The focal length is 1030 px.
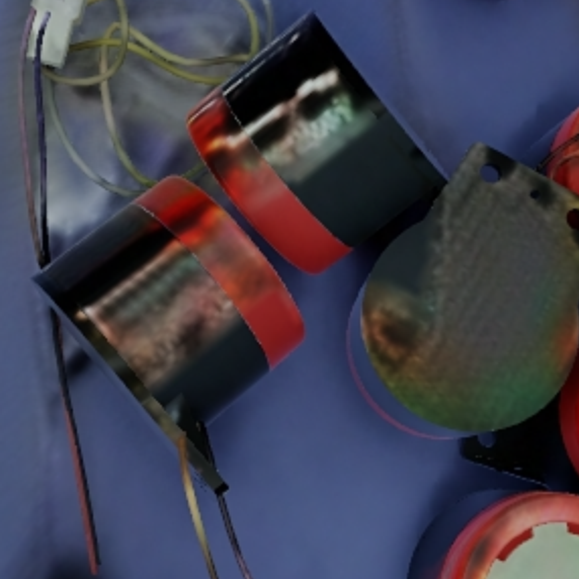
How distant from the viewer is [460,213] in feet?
0.815

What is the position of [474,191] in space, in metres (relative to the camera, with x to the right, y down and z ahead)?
(0.046, -0.024, 0.250)

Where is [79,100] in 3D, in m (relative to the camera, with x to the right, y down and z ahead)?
(-0.057, -0.052, 0.284)

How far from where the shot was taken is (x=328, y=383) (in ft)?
0.925

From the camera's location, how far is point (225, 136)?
9.34 inches

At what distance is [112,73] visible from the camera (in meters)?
0.281

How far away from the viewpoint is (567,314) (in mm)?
245

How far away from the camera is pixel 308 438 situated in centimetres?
27.8

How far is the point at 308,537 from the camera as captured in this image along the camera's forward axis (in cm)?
27.4

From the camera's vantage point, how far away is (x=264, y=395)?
0.913ft

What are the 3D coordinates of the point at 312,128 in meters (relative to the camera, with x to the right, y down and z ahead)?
(0.005, -0.036, 0.230)

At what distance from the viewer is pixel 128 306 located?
8.81 inches
